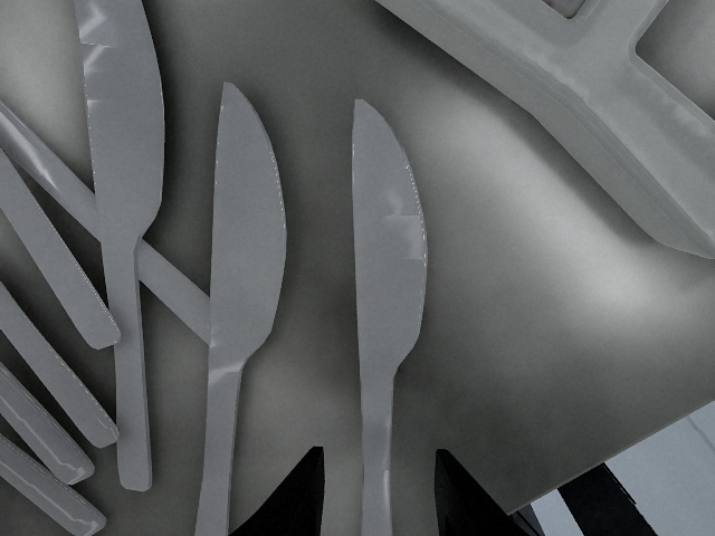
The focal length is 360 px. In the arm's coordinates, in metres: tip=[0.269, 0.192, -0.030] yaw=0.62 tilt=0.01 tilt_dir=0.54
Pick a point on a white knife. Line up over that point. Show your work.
White knife: at (383, 337)
Going straight down, the gripper lands at: (378, 429)
Error right in the picture ≈ 0.001 m
Error up in the picture ≈ 0.031 m
Picture right, in the arm's axes = (cos(yaw), sin(yaw)) = (cos(0.62), sin(0.62)) = (0.814, 0.581)
Picture up, in the arm's axes = (-sin(yaw), cos(yaw)) = (-0.581, 0.814)
Move = error right * picture right + error up * picture up = 0.001 * (0.814, 0.581) + 0.031 * (-0.581, 0.814) = (-0.017, 0.026) m
New position = tip + move = (0.269, 0.192) + (-0.017, 0.026) = (0.252, 0.218) m
Length of the move = sqrt((-0.017)^2 + 0.026^2) = 0.031 m
Already lined up (within 0.02 m)? 0.031 >= 0.02, so no
